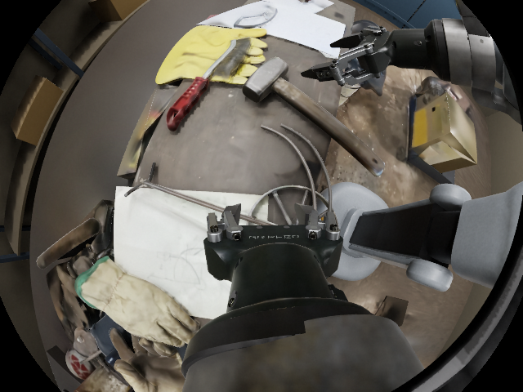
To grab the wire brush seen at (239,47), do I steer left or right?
left
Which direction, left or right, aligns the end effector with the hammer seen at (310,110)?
right
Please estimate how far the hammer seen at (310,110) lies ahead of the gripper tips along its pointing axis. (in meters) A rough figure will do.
0.12 m
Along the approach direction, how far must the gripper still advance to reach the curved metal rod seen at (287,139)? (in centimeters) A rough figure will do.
11 cm
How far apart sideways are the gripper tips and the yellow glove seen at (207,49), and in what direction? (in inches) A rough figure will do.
left 5 in
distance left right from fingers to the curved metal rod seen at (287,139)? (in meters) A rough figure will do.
right 0.04 m
